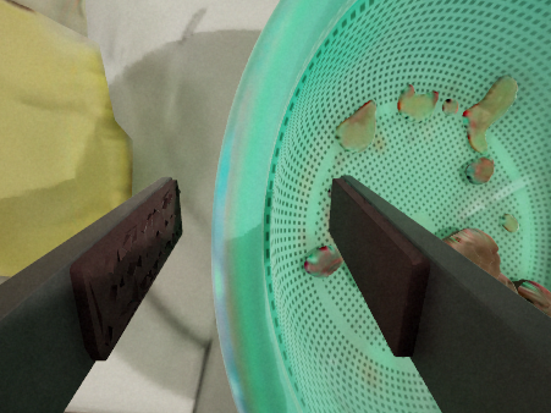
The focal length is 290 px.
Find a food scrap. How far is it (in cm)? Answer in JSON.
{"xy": [478, 176], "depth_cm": 20.9}
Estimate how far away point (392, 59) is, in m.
0.178
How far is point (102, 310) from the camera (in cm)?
4.9
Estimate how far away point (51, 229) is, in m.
0.195
